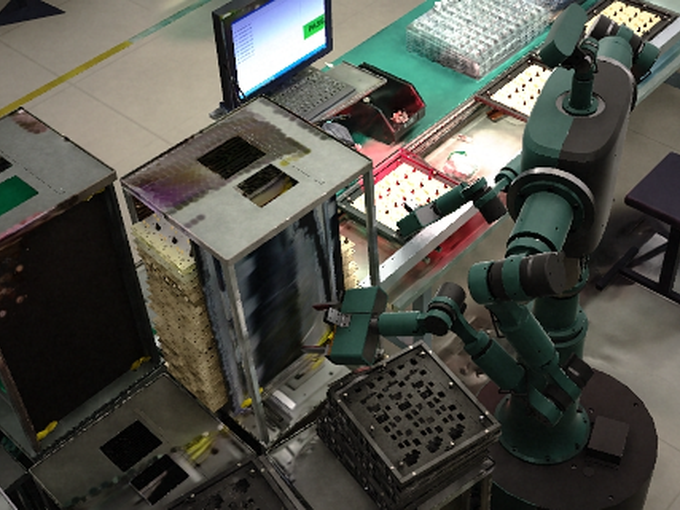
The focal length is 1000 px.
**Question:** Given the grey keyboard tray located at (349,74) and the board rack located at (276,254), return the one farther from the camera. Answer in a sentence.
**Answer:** It would be the grey keyboard tray.

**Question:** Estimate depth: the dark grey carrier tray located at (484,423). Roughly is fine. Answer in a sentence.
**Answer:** It's about 2.0 m away.

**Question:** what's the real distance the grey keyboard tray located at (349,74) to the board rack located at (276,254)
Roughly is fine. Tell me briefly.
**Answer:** 0.9 m or so.

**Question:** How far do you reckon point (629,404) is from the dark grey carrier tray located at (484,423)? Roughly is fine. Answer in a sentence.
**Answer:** I get 0.9 m.

